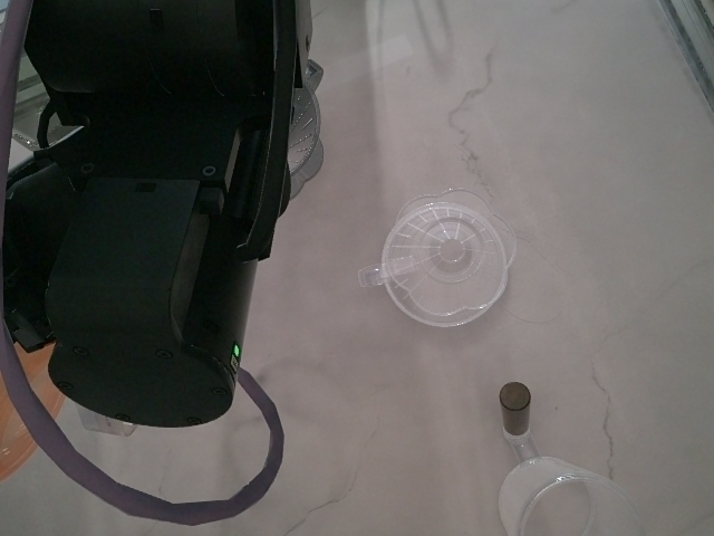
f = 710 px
> Determine whether the clear carafe at pixel x=538, y=494 or point x=594, y=340 is closer to the camera. Answer in JSON.
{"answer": "clear carafe at pixel x=538, y=494"}
> Determine whether the clear dripper at pixel x=427, y=290 or point x=364, y=95 is closer to the camera. Answer in JSON.
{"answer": "clear dripper at pixel x=427, y=290"}
> Determine whether point x=29, y=38 or point x=568, y=318 is closer to the camera. Answer in JSON.
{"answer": "point x=29, y=38"}
> Determine whether point x=75, y=83 or point x=395, y=451 is closer to the camera. Answer in JSON.
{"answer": "point x=75, y=83"}
> Between the clear dripper at pixel x=427, y=290 and the clear carafe at pixel x=538, y=494, how far is it? In metres, please. Answer in JSON.
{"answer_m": 0.161}
> Is the separation between point x=93, y=346 and the camera under 0.29 meters? Answer in JSON.
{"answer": true}
